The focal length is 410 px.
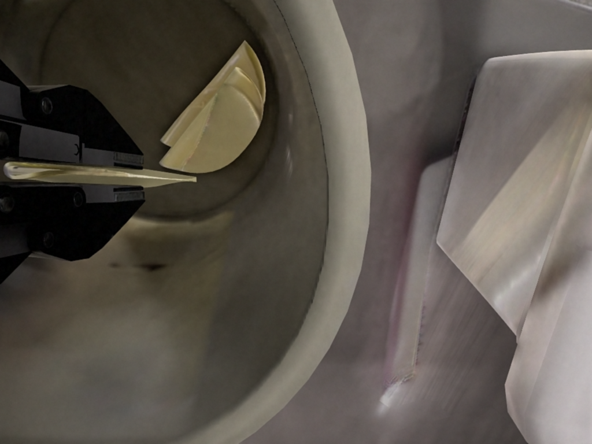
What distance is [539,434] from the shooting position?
16.3 cm

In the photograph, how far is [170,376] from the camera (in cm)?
16.7

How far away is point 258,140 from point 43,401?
199 millimetres

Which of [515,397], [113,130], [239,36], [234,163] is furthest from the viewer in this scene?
[234,163]

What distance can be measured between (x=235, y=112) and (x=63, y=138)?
165 millimetres

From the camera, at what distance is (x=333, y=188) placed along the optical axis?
97 millimetres

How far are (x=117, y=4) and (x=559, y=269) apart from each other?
0.912 feet

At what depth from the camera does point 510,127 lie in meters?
0.23

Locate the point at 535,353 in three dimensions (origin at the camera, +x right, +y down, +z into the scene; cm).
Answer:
(9.1, 5.0, 15.7)

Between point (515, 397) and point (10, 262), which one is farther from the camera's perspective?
point (515, 397)

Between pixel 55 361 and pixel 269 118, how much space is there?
0.633 feet

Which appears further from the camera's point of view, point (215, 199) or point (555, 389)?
point (215, 199)

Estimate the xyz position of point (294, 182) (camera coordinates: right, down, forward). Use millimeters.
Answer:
(-1, -20, 204)

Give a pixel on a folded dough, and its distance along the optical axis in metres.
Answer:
[223, 134], 0.275 metres

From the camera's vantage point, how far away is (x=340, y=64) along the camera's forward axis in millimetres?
86

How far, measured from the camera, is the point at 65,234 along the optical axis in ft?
0.38

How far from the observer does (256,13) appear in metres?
0.24

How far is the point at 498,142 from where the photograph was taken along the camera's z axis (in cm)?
24.5
